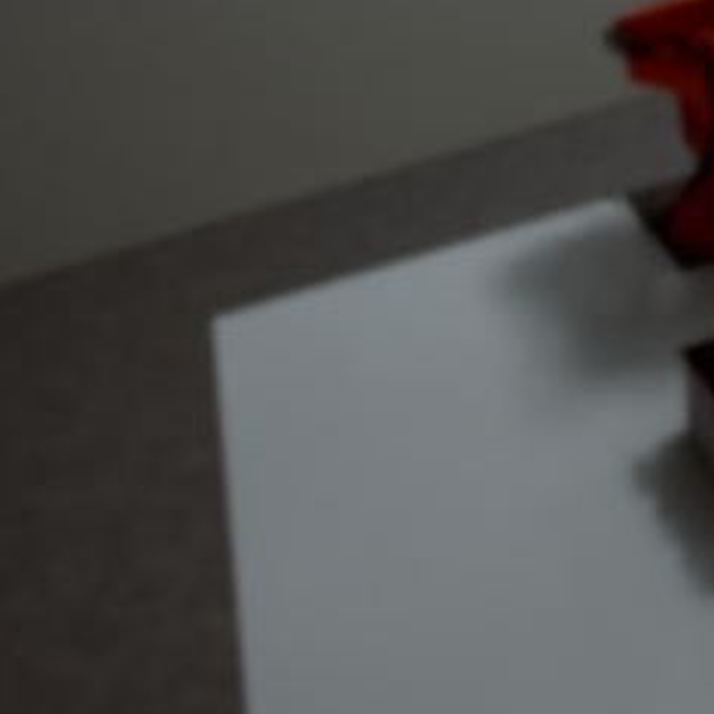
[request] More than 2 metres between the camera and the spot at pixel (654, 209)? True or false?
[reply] false
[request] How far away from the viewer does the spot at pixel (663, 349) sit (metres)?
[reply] 0.754 metres
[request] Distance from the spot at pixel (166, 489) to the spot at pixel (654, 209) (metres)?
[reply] 1.359 metres
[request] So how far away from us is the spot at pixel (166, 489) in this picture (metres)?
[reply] 2.112 metres
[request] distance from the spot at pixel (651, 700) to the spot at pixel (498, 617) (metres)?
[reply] 0.093 metres
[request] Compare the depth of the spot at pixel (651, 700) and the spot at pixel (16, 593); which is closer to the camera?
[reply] the spot at pixel (651, 700)
